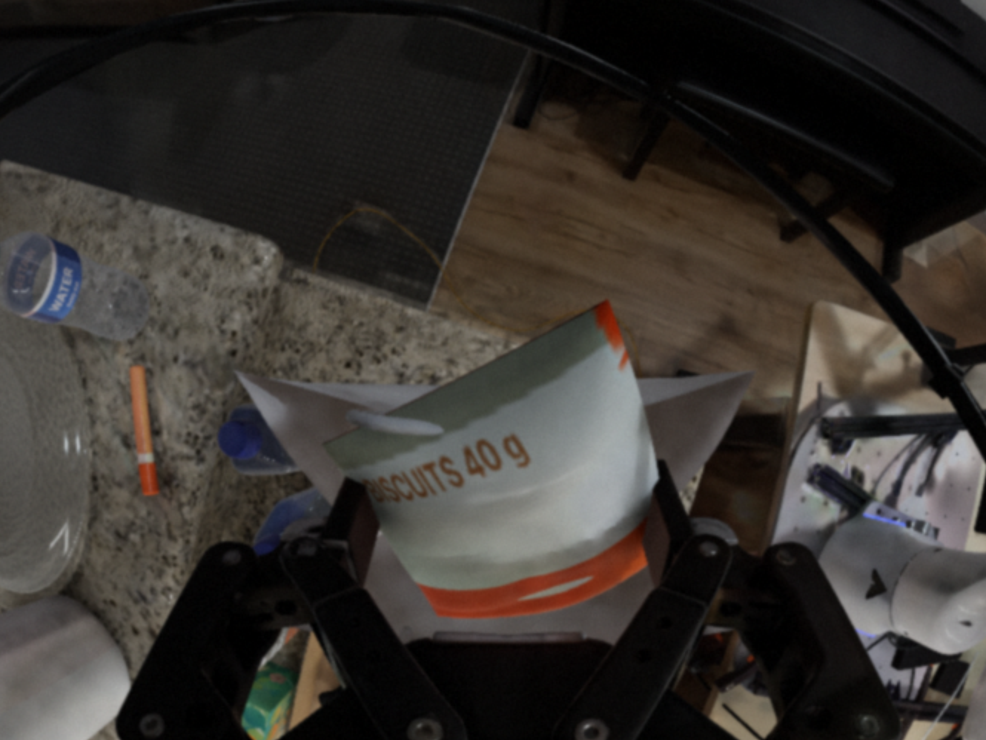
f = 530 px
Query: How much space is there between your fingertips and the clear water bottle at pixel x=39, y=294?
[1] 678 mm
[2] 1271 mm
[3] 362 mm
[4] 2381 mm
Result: 3
